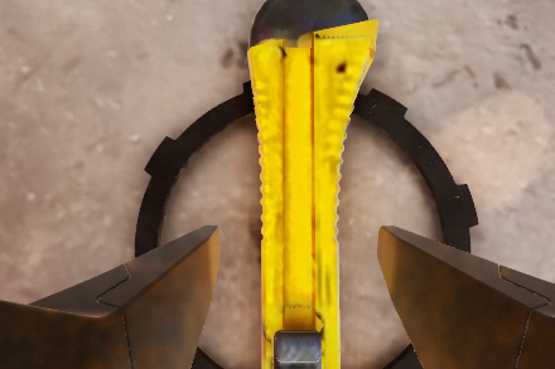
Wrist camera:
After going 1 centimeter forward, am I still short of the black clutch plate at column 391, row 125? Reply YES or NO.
YES
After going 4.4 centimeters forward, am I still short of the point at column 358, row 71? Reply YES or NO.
NO
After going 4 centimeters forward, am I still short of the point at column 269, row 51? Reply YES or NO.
NO
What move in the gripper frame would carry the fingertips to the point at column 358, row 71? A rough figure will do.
right by 2 centimeters, up by 5 centimeters, forward by 2 centimeters
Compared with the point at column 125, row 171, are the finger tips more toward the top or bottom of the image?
bottom
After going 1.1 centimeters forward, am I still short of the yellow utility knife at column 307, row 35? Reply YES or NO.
YES
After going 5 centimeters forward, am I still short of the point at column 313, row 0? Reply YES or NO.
NO
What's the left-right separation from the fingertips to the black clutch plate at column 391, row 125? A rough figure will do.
right by 3 centimeters
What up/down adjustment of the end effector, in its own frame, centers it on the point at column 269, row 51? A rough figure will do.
up by 6 centimeters
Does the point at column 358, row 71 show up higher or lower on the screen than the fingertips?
higher
